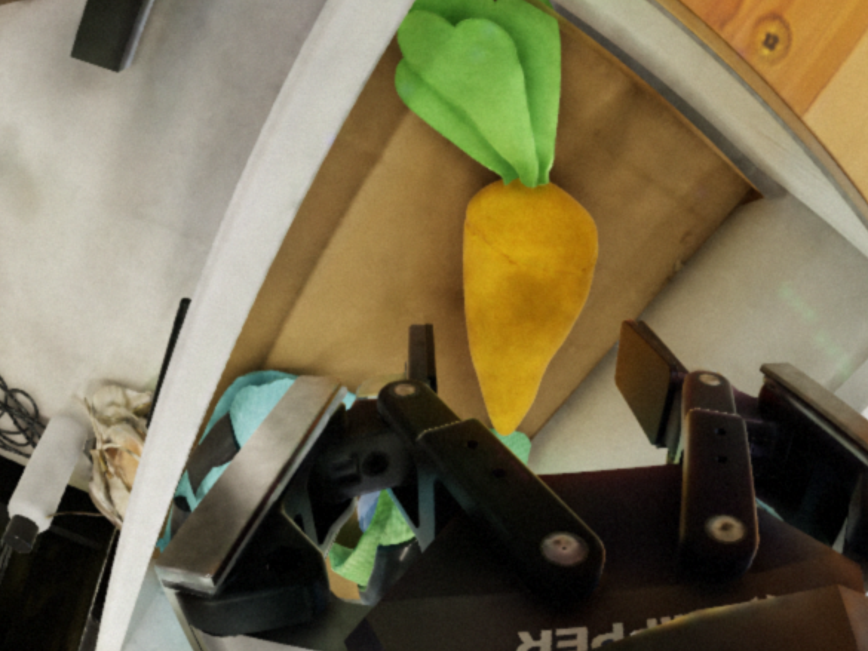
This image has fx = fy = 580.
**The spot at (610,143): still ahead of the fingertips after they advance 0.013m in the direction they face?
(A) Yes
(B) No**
A

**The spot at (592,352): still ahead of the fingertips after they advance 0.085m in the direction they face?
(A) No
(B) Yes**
A

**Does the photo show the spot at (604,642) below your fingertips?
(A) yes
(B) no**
A

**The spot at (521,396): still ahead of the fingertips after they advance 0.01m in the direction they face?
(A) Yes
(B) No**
A

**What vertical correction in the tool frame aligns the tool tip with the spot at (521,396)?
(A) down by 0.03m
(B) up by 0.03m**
A

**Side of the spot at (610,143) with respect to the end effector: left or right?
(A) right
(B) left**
A

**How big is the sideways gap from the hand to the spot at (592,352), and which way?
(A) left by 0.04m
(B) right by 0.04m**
B

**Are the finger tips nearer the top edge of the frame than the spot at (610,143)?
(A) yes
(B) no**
B

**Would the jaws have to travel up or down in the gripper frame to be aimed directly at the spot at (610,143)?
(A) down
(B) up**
B

